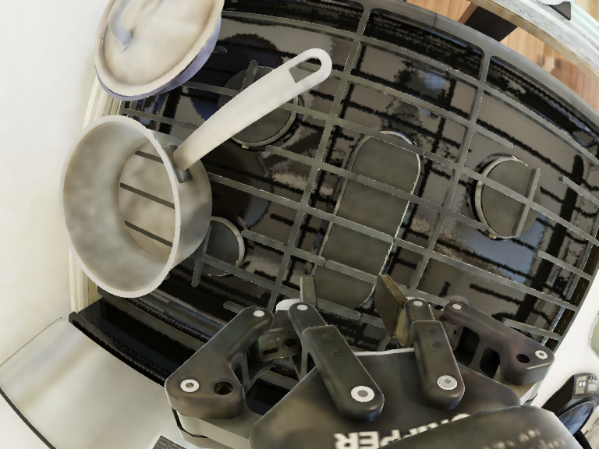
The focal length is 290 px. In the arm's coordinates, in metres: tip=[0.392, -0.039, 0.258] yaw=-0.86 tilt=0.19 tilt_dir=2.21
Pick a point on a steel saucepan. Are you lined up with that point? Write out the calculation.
Steel saucepan: pixel (95, 164)
Where the gripper would land: (346, 229)
Gap right in the image ≈ -0.307 m
Gap up in the image ≈ 0.082 m
Image right, in the arm's axes = (cos(yaw), sin(yaw)) = (cos(-0.86), sin(-0.86)) = (0.652, -0.758)
Image up, in the arm's axes = (-sin(yaw), cos(yaw)) = (0.758, 0.652)
Move = gap right × image right + gap up × image up = -0.307 × (0.652, -0.758) + 0.082 × (0.758, 0.652) = (-0.138, 0.286) m
Target = tip + move = (0.392, -0.039) + (-0.138, 0.286) = (0.254, 0.247) m
Length of the move = √((-0.138)² + 0.286²) = 0.318 m
Lined up (within 0.02 m)? 0.318 ≥ 0.02, so no
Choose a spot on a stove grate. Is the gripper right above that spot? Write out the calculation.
Stove grate: pixel (391, 8)
Where the gripper would land: (346, 229)
Gap right in the image ≈ 0.048 m
Gap up in the image ≈ 0.264 m
Image right, in the arm's axes = (cos(yaw), sin(yaw)) = (cos(-0.86), sin(-0.86)) = (0.652, -0.758)
Image up, in the arm's axes = (-sin(yaw), cos(yaw)) = (0.758, 0.652)
Move = gap right × image right + gap up × image up = 0.048 × (0.652, -0.758) + 0.264 × (0.758, 0.652) = (0.231, 0.136) m
Target = tip + move = (0.392, -0.039) + (0.231, 0.136) = (0.623, 0.097) m
Length of the move = √(0.231² + 0.136²) = 0.268 m
Lined up (within 0.02 m)? 0.268 ≥ 0.02, so no
